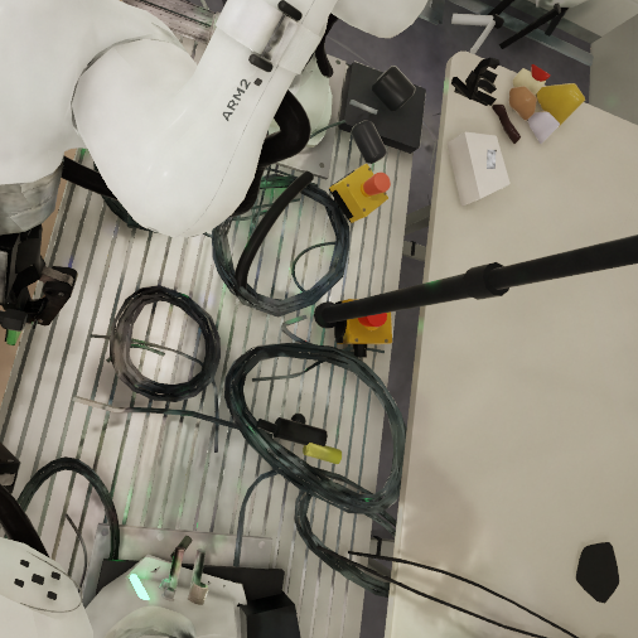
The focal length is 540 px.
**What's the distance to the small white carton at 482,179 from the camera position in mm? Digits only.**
940

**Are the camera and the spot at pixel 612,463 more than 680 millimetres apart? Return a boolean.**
True

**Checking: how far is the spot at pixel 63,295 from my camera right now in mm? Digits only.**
459

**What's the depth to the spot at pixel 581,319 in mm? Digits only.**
1073

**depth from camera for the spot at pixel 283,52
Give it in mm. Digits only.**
285

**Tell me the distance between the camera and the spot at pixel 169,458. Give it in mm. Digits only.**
805

